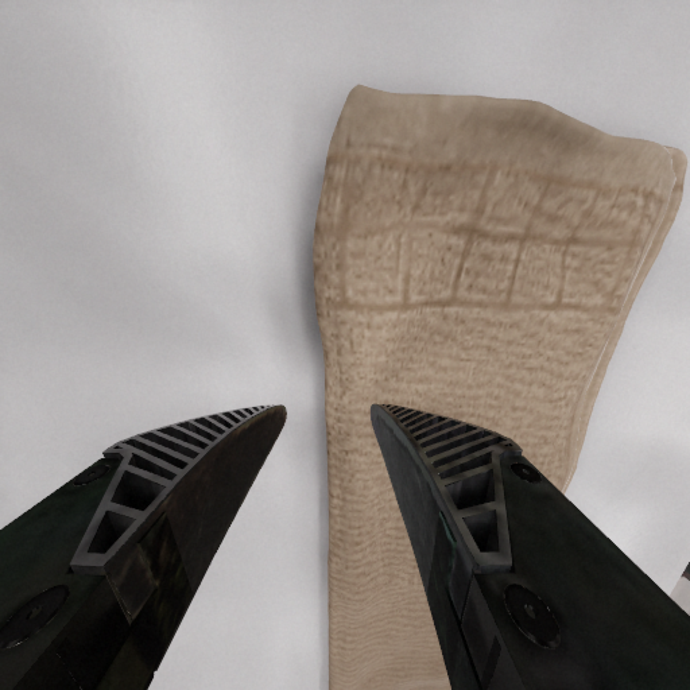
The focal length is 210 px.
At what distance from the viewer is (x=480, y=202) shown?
0.264 ft

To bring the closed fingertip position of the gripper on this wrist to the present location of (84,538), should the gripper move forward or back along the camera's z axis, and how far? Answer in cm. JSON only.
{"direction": "back", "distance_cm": 6.8}

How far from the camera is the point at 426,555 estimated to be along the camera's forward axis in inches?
1.79

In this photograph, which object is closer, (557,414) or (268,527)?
(557,414)

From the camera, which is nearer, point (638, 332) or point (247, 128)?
point (247, 128)

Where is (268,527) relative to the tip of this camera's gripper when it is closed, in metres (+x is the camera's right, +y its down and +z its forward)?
(-0.044, 0.098, 0.042)

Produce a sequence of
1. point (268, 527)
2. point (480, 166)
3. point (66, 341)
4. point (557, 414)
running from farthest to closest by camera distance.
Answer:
1. point (268, 527)
2. point (557, 414)
3. point (66, 341)
4. point (480, 166)

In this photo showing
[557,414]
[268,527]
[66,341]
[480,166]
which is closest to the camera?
[480,166]

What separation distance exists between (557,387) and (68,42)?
256 millimetres

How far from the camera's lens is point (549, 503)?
3.9 centimetres

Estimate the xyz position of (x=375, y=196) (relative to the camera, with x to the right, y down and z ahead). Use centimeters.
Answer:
(1.1, -5.3, 7.5)

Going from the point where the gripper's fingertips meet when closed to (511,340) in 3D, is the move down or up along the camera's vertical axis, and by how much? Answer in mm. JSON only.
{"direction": "up", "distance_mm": 28}

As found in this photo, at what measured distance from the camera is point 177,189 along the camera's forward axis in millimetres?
88

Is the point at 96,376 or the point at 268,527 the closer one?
the point at 96,376

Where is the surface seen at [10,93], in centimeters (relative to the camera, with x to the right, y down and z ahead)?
(-12.2, -9.2, 7.6)

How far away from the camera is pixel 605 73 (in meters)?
0.090

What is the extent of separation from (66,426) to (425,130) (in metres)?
0.212

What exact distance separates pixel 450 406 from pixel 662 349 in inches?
5.70

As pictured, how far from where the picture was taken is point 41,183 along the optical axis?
8.4 centimetres

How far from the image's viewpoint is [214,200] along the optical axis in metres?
0.090

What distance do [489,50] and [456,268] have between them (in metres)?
0.087

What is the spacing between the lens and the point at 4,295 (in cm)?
9.3

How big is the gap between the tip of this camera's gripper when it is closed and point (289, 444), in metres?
0.050

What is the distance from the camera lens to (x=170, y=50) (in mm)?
77

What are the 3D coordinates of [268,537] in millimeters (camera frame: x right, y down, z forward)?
(-53, 133, 144)

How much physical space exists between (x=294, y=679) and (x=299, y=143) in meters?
0.410

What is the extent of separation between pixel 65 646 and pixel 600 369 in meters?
0.210
